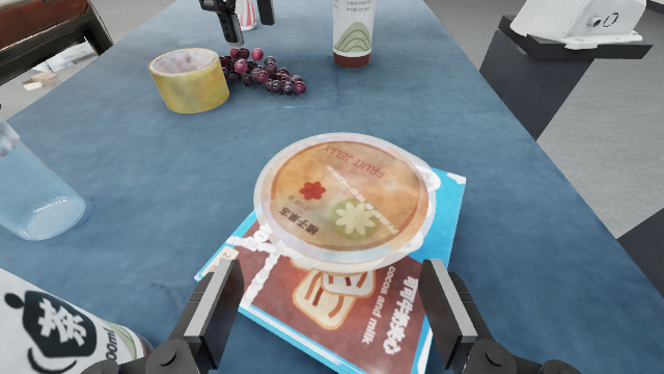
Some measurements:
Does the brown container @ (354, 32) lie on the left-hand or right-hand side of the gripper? Right.
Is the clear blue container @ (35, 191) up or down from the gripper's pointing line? Down.
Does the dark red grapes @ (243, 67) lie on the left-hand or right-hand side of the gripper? Left.
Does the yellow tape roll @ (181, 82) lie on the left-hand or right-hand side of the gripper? Left.
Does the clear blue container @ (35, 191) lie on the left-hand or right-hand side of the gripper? Left.
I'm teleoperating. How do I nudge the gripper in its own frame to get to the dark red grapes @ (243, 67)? Left 5.2 inches, up 2.1 inches and forward 13.4 inches.
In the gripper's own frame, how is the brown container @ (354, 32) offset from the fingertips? Right 1.4 inches, up 3.8 inches and forward 15.5 inches.
